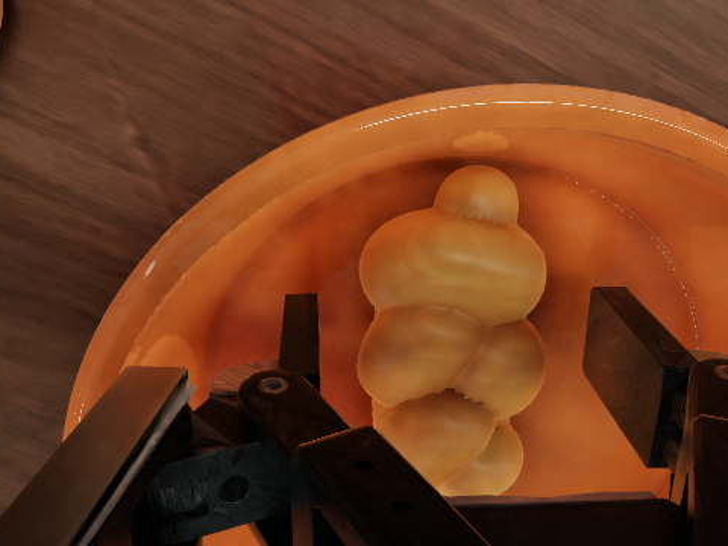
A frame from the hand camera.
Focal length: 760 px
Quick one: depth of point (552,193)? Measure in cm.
around 16.8 centimetres
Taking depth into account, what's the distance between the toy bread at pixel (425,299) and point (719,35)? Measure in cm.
around 8.3 centimetres
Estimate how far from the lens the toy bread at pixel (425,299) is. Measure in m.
around 0.149 metres
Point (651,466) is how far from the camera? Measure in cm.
around 14.0 centimetres
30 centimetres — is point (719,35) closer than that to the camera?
yep
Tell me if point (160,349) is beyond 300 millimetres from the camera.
nope
